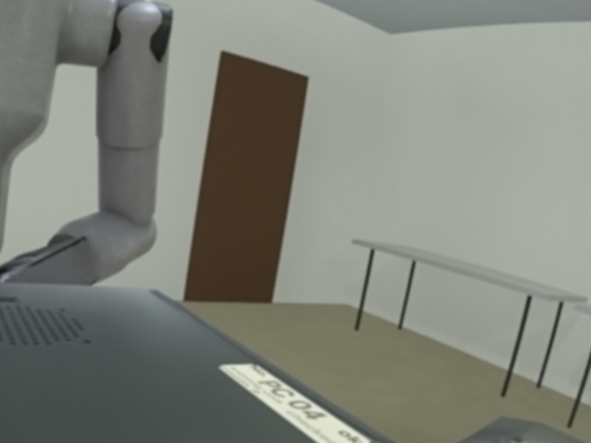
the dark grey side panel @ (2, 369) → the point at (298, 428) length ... 15.5cm
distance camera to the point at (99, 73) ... 62.7cm
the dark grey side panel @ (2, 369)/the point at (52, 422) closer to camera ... the point at (52, 422)
